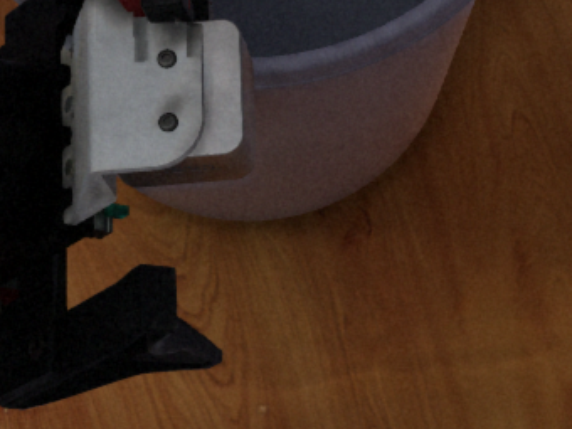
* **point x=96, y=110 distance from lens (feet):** 2.6
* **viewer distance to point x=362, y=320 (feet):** 4.2
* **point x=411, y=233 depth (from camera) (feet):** 4.2
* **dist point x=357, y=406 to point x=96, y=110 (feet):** 1.7
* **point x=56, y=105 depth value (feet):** 2.7
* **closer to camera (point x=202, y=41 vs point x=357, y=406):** point x=202, y=41
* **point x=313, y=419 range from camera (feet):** 4.2
